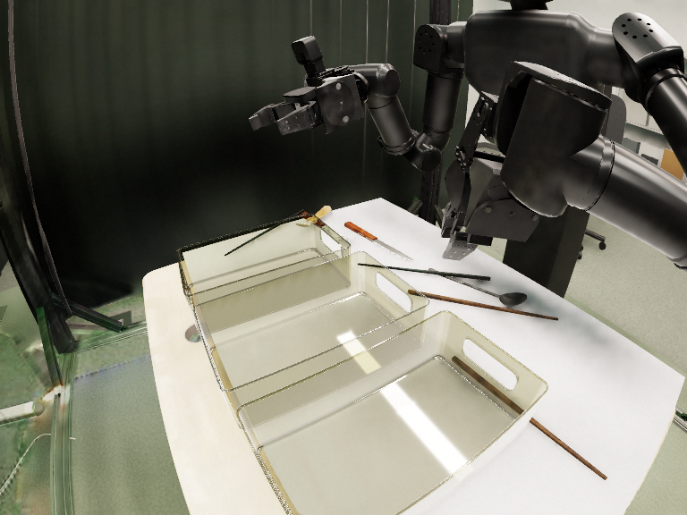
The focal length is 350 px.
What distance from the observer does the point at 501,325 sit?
0.47m

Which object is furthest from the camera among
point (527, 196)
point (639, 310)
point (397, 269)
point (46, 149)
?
point (639, 310)

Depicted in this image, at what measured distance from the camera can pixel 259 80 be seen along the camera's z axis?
144.6cm

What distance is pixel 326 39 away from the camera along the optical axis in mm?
1506

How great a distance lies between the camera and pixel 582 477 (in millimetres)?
249

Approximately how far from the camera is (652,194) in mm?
214

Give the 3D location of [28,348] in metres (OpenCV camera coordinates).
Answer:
(-1.528, 0.440, 1.152)

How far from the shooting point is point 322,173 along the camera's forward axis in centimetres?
185.5

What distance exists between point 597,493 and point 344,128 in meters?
1.84

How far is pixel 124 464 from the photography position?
0.80 meters

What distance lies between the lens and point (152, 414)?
0.98 metres

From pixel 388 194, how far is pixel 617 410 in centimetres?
196.2

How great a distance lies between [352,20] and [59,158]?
1.55m

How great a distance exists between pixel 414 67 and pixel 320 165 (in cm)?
87.6

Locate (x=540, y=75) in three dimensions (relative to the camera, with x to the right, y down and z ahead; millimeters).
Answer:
(163, -150, 228)

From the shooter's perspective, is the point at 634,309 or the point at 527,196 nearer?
the point at 527,196

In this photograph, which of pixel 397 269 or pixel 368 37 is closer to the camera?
pixel 397 269
